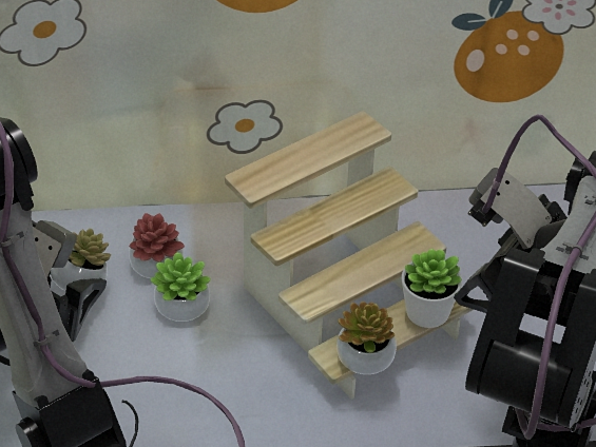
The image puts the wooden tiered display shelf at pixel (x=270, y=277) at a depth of 1.78 metres.
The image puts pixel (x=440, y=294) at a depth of 1.72 metres.
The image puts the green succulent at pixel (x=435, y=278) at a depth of 1.72 metres.
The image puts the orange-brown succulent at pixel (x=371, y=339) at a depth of 1.67 metres.
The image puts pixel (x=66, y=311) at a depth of 1.73 metres.
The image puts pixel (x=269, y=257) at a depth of 1.71 metres.
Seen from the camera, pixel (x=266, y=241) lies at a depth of 1.72 metres.
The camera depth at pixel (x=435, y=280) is 1.71 metres.
